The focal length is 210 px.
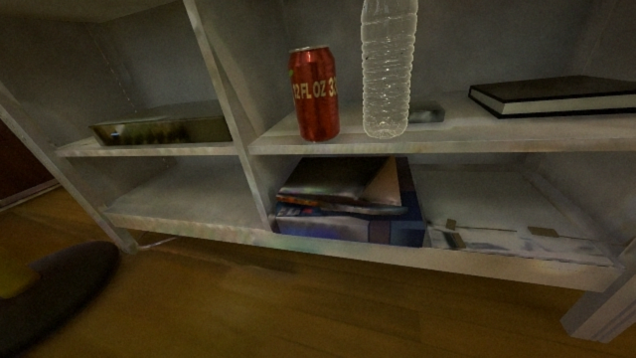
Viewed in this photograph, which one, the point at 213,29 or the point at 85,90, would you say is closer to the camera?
the point at 213,29

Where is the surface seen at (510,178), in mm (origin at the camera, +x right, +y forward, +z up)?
(434, 467, 1)

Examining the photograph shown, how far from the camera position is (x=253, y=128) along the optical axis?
1.201 ft

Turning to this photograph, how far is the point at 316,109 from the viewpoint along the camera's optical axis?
0.918 feet

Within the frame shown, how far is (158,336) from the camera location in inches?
17.76

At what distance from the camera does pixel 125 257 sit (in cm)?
67.3

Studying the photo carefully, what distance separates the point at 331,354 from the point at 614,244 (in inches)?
19.14

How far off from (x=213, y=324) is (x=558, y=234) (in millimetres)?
673

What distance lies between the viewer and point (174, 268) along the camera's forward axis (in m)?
0.608

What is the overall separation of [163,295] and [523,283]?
2.787ft

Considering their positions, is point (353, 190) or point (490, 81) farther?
point (490, 81)

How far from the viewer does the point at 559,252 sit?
0.307 metres

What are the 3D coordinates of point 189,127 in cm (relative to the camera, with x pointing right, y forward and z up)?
(-23.5, 37.8, 9.3)

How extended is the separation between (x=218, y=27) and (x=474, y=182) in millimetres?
570

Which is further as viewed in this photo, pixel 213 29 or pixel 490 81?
pixel 490 81

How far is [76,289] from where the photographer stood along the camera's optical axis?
53.7 cm

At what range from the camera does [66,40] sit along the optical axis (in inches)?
21.34
